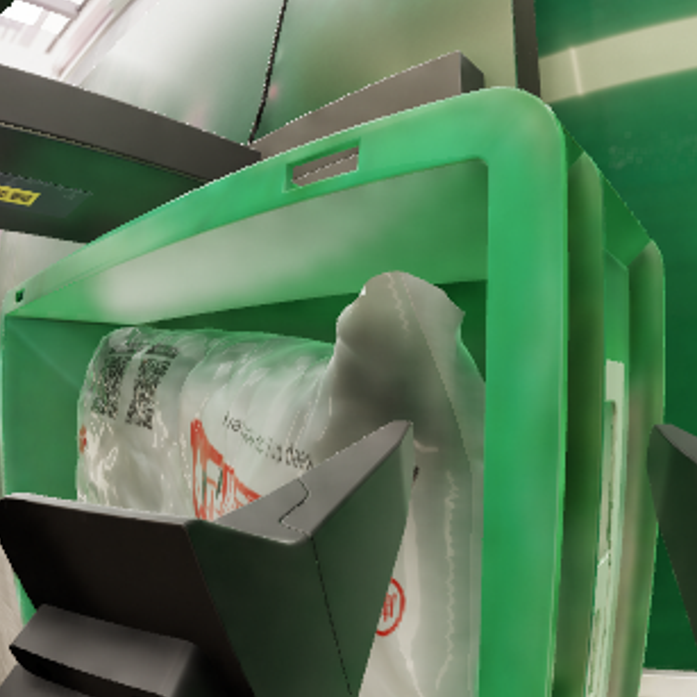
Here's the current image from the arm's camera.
Which is closer to where the photo was taken from, point column 114, row 223 or point column 216, row 375? point column 216, row 375
What's the depth of point column 248, row 48 in this frame, in cm? 43.3
What is the distance between point column 248, row 48 and point column 7, row 269, measured point to point, in cm? 80.5
